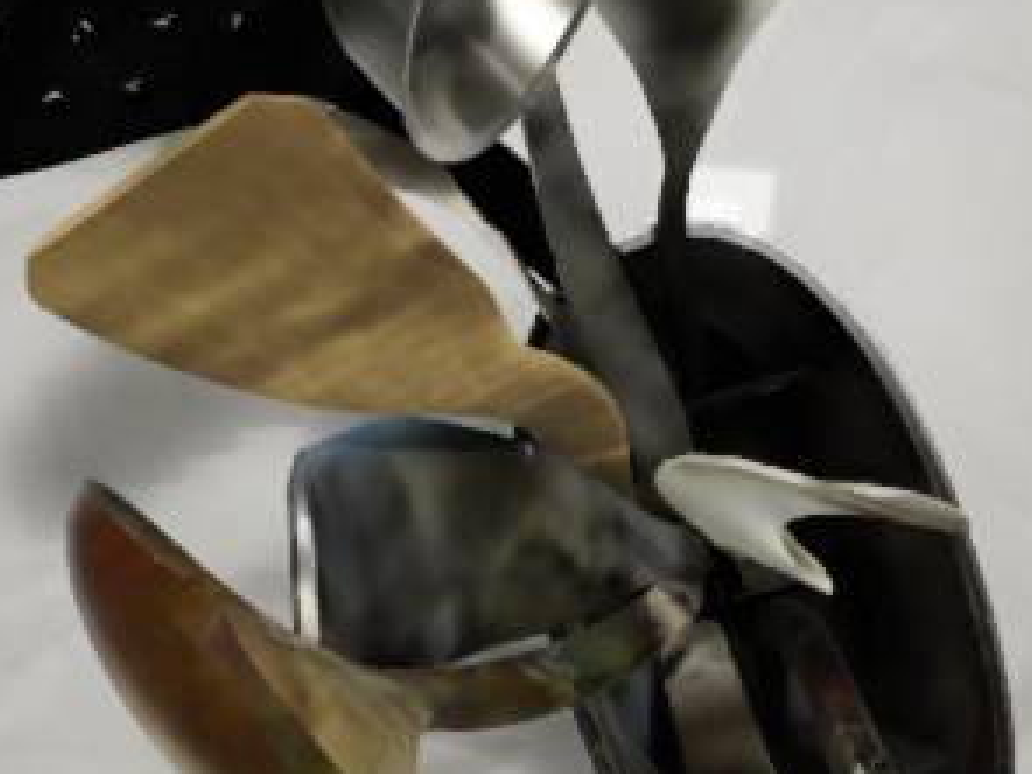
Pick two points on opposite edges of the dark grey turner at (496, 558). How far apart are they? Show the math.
Real span ≈ 5.5 cm
Opposite edges: (496, 434), (496, 647)
Span in the image = 647 - 434 = 213 px
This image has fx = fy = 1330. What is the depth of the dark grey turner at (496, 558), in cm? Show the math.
Distance from the camera = focal length * real span / span in the image = 1330 * 5.5 / 213 = 34.3 cm
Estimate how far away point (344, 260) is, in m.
0.224
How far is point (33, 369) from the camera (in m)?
0.504
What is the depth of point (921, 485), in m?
0.349
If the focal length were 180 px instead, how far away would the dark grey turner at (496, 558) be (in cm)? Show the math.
Distance from the camera = focal length * real span / span in the image = 180 * 5.5 / 213 = 4.6 cm
